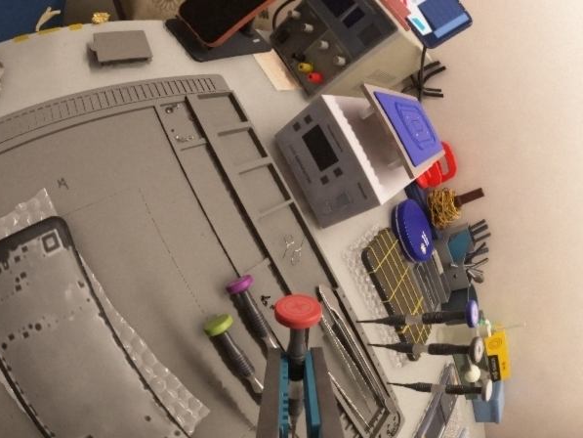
Prompt: Which is closer to the hand's fingertips, the black rectangular slab seen at x=395, y=282 or the white-capped screwdriver seen at x=421, y=386?
Response: white-capped screwdriver

Prompt: whats the distance to the screen separator machine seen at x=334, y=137 from the gripper fingers
[cm]
Response: 17.1

Prompt: How far does the bubble wrap seen at x=377, y=312 sit from the gripper fingertips (cm)?
Response: 17.7

